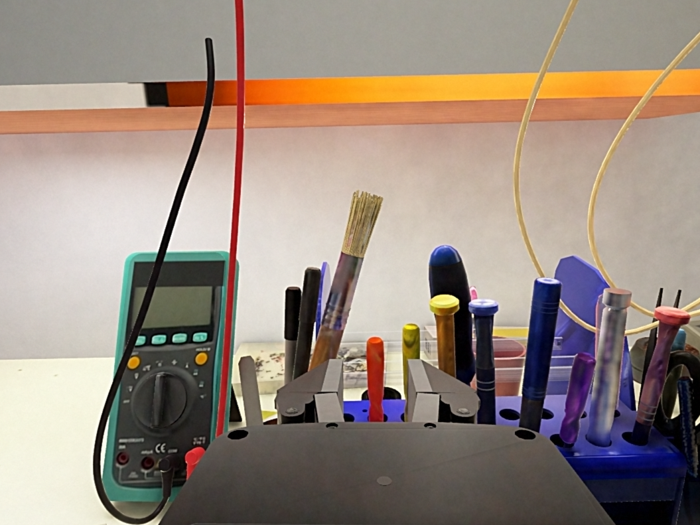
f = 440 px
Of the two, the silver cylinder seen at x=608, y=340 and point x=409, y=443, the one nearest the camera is point x=409, y=443.
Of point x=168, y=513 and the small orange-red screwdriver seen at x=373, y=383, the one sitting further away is the small orange-red screwdriver seen at x=373, y=383.
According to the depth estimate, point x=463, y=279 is 24 centimetres from the camera.
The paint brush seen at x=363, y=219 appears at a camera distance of 23 centimetres.
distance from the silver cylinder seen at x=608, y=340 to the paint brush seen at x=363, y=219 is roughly 14 centimetres
